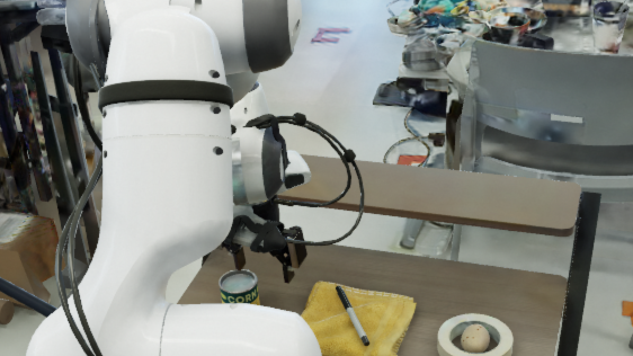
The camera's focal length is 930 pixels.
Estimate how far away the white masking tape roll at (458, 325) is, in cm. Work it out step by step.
Actual size ≈ 11.1 cm
Edges: (438, 340), (512, 346)
Size in pixels = √((512 - 438)² + (346 - 340)²) = 74 px
Depth = focal length × actual size / size in pixels = 930 × 11.1 / 74 = 139.5 cm
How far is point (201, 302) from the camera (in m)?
1.617
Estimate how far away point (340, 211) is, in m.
3.089
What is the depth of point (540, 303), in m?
1.526
